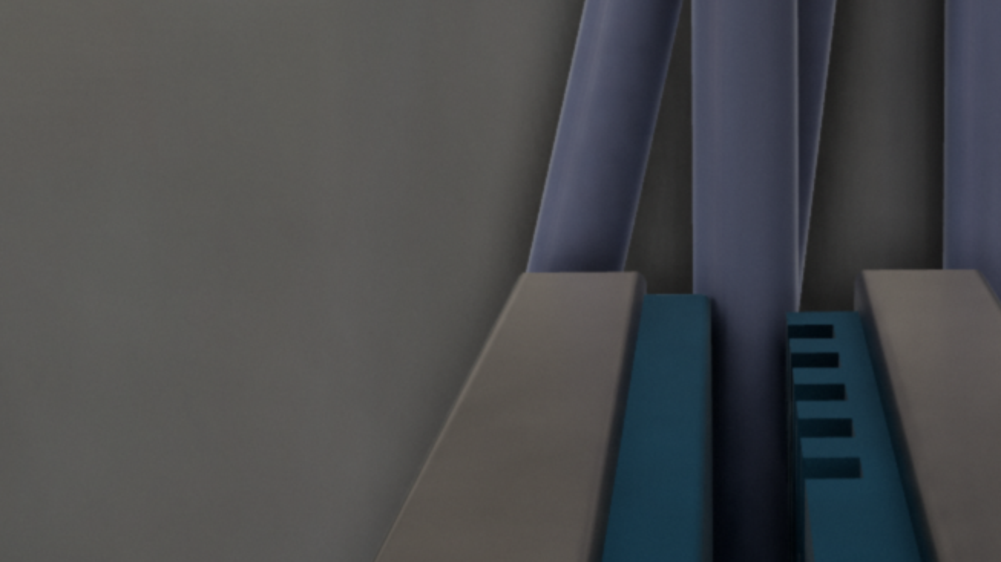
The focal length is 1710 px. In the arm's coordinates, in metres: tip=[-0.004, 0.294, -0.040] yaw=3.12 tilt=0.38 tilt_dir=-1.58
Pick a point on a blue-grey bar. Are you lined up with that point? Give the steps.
Blue-grey bar: at (978, 91)
Spot straight below the gripper: (750, 501)
Error right in the picture ~ 0.013 m
Error up in the picture ~ 0.022 m
Picture right, in the arm's axes = (cos(yaw), sin(yaw)) = (cos(3.12), sin(3.12)) = (-1.000, 0.022)
Picture up, in the arm's axes = (-sin(yaw), cos(yaw)) = (-0.022, -1.000)
Move = error right * picture right + error up * picture up = 0.013 * (-1.000, 0.022) + 0.022 * (-0.022, -1.000) = (-0.013, -0.022) m
Target = tip + move = (-0.004, 0.294) + (-0.013, -0.022) = (-0.017, 0.272) m
Distance to move = sqrt((-0.013)**2 + (-0.022)**2) = 0.026 m
Lined up (within 0.02 m)? 0.026 >= 0.02, so no
